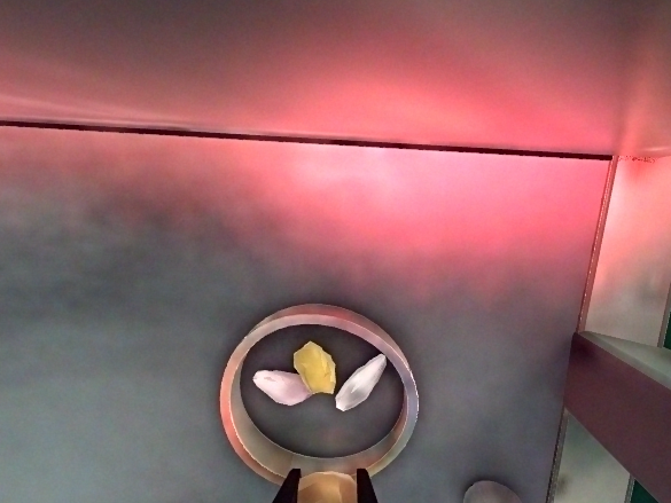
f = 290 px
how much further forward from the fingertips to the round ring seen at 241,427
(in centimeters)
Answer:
3.0
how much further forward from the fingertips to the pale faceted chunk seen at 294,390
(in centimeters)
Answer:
3.6
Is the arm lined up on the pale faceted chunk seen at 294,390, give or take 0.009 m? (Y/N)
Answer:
N
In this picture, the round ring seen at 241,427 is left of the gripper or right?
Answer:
left
